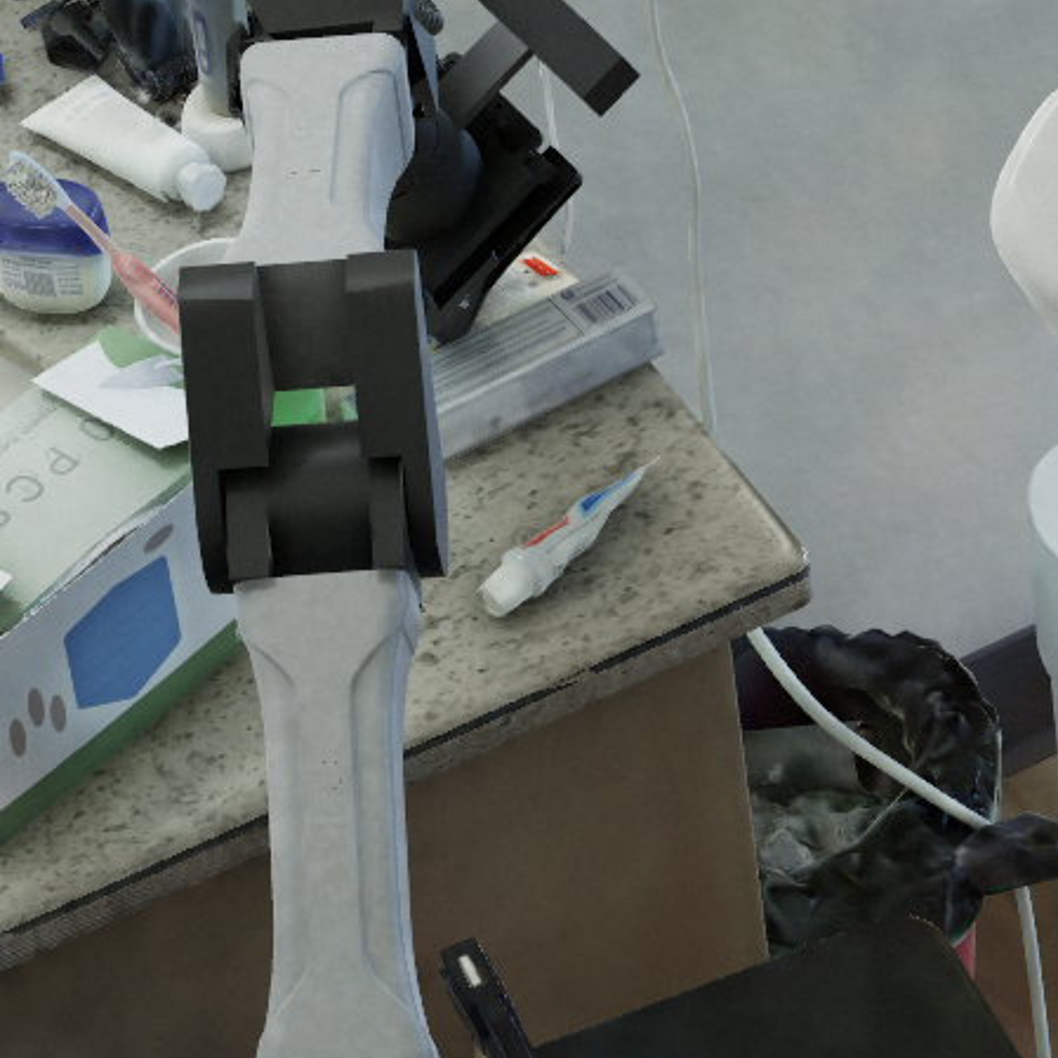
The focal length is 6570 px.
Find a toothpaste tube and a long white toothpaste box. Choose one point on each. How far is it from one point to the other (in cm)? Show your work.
Toothpaste tube: pixel (552, 545), depth ~ 279.3 cm
Long white toothpaste box: pixel (526, 349), depth ~ 286.9 cm
Gap across the image ~ 8.6 cm
Depth gap = 286.9 - 279.3 = 7.6 cm
Total distance = sqrt(gap across the image**2 + depth gap**2) = sqrt(8.6**2 + 7.6**2) = 11.5 cm
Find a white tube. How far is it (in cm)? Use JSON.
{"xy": [97, 126], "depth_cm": 300.7}
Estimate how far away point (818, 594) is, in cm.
371.9
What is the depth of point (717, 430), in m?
3.595
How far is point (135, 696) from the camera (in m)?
2.742
